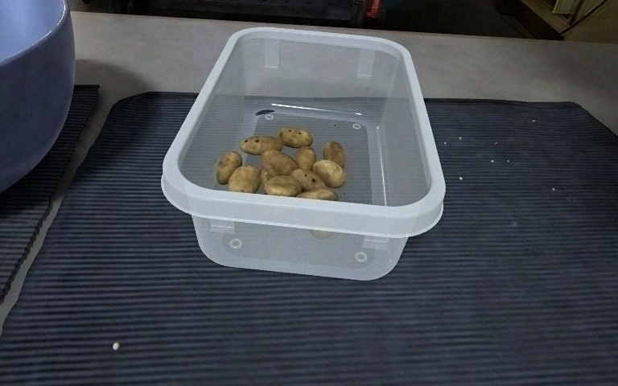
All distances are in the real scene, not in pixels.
**Question:** Measure how far the spot at pixel [100, 88] and the spot at pixel [485, 270] are from each other.
**Answer:** about 26.1 centimetres

**Question:** What is the depth value of the spot at pixel [72, 20]?
**Answer:** about 35.9 centimetres

**Question:** Work out how far the spot at pixel [10, 148] is from the camera's viewpoint.
**Answer:** about 15.9 centimetres

**Question:** Depth of the spot at pixel [445, 127] from the viewer?
**Answer:** about 27.4 centimetres

